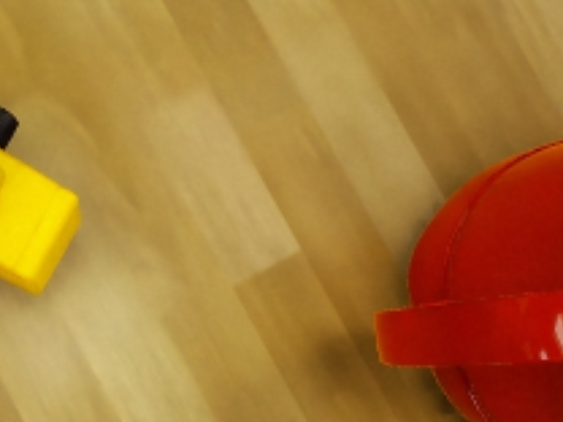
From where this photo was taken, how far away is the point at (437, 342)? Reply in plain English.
The picture puts the point at (437, 342) at a depth of 0.143 meters.
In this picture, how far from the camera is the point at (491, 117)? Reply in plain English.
The point at (491, 117) is at a depth of 0.246 meters.
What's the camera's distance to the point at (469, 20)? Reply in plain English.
The point at (469, 20) lies at roughly 0.252 meters from the camera.
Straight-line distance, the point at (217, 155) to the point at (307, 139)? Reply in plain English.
The point at (217, 155) and the point at (307, 139) sit about 0.032 meters from each other.
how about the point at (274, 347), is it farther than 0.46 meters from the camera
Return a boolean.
false
